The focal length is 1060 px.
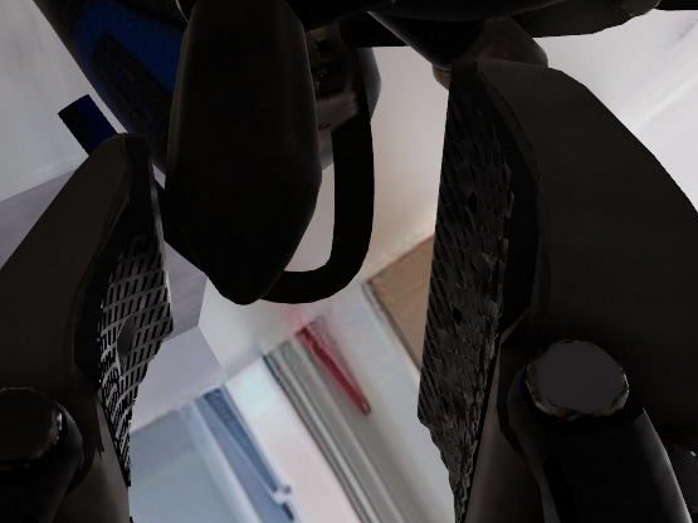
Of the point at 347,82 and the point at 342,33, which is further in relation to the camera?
the point at 347,82

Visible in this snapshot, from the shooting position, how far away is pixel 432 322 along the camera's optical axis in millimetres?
127

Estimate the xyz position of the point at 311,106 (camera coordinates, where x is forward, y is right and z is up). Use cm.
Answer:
(13.4, -0.5, 2.0)

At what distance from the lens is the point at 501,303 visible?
0.304ft

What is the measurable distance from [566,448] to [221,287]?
0.168 ft

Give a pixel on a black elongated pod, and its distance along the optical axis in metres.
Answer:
(215,182), 0.120 metres

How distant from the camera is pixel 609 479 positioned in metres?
0.076

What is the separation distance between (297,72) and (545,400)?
68 mm

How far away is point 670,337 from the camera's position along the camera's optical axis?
0.090m

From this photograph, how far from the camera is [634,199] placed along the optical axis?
0.090 m

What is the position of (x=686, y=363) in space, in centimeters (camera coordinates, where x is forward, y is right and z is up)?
(9.2, 2.9, -0.9)

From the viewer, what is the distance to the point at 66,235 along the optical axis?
11.0cm

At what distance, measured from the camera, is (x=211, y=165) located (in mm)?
121

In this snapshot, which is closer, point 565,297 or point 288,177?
point 565,297

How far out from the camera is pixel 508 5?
0.528 ft

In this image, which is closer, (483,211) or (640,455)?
(640,455)

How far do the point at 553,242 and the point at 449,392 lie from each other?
1.77 inches
